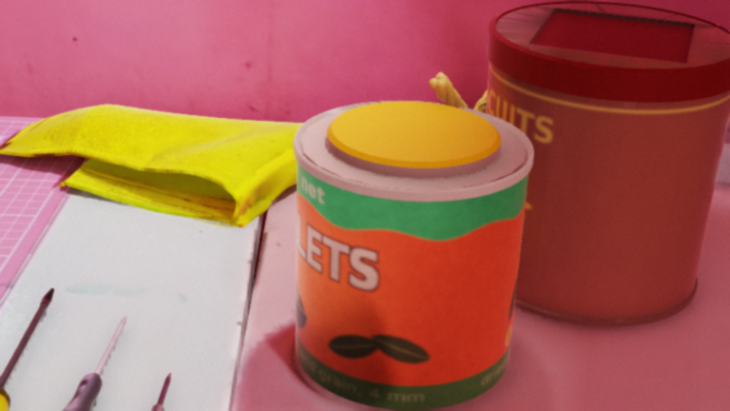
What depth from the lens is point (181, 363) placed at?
0.49 meters

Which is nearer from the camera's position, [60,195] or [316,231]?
[316,231]

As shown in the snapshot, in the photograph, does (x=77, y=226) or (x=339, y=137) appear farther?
(x=77, y=226)

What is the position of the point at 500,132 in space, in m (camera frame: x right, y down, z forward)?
(0.061, -0.033, 0.476)

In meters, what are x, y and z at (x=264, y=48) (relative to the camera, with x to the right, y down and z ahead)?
(-0.072, -0.113, 0.752)

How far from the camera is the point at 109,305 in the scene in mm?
530

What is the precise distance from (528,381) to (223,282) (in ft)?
0.56

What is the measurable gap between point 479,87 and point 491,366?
33.2cm

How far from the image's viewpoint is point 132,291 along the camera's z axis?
54.4cm

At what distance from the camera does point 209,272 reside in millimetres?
565

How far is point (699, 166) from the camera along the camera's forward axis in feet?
1.66

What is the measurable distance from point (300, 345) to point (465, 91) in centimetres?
33.2

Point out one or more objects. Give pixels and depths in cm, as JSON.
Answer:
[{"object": "yellow cloth", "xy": [187, 180], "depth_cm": 66.7}, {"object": "yellow screwdriver", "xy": [6, 376], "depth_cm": 45.5}]

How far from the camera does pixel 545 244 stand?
523 millimetres

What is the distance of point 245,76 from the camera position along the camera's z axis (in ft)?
2.50

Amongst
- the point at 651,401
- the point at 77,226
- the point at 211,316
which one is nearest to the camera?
the point at 651,401

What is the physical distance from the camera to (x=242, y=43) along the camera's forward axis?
75.1 centimetres

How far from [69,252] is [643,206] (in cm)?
30.8
